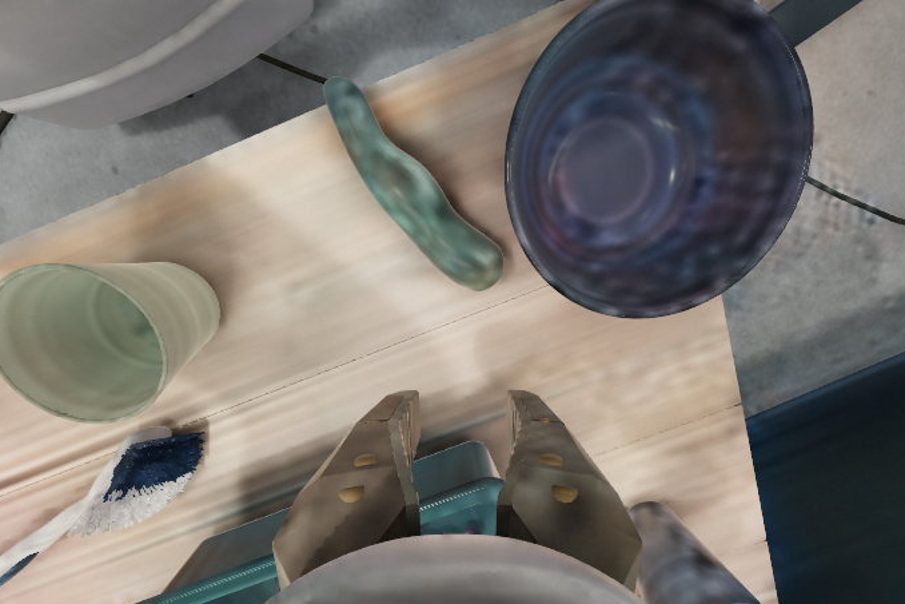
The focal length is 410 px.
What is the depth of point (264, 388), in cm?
29.4
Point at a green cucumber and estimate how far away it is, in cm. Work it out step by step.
Position in the image: (477, 271)
Opposite edges: (323, 94), (492, 286)
Span in the image = sqrt((492 - 323)**2 + (286 - 94)**2) = 256 px
Real span ~ 14.2 cm
Depth = focal length * real span / span in the image = 410 * 14.2 / 256 = 22.7 cm
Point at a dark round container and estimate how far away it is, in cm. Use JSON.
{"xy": [686, 132], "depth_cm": 23.8}
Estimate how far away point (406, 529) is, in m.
0.109
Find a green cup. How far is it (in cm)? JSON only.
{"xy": [116, 320], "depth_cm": 26.0}
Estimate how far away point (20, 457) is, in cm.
30.1
